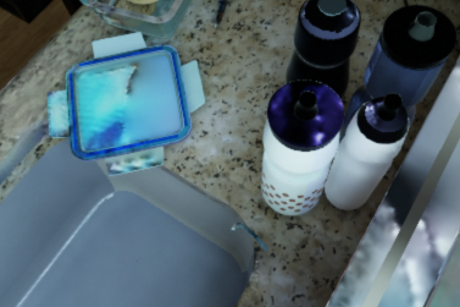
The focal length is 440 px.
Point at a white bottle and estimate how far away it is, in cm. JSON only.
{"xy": [353, 163], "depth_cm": 47.4}
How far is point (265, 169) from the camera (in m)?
0.517
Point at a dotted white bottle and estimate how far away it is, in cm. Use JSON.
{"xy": [306, 180], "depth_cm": 49.0}
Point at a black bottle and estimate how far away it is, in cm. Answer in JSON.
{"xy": [337, 54], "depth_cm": 48.6}
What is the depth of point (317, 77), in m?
0.529
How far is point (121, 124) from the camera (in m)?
0.661
